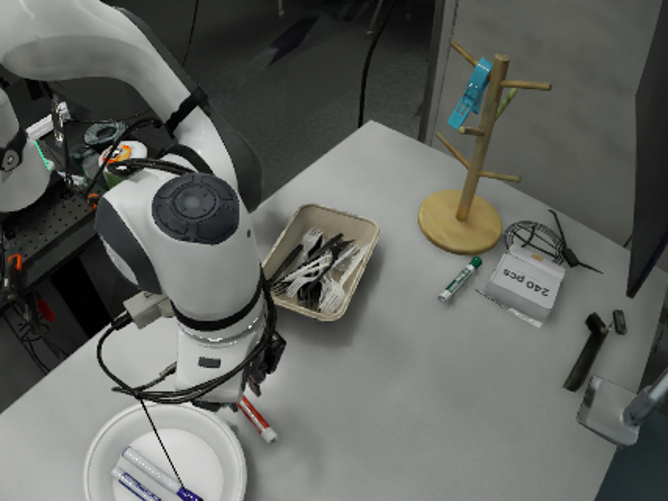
From the viewpoint of this photo, the dark elongated block near (588,357) is 73 centimetres away.
The z-distance from the camera to the blue clip near (476,82) is 70 centimetres.
The real-world distance between the white box near (542,281) and the blue clip near (476,82) is approximately 35 centimetres.
The white box near (542,281) has a depth from the camera of 79 centimetres.
The distance between the lens and the wooden peg stand near (462,224) is 90 centimetres.
In this image, the depth of the beige tray near (326,215) is roughly 88 centimetres.
The spot at (196,90) is at a depth of 45 centimetres.
The range from the camera to the spot at (127,240) is 39 centimetres.
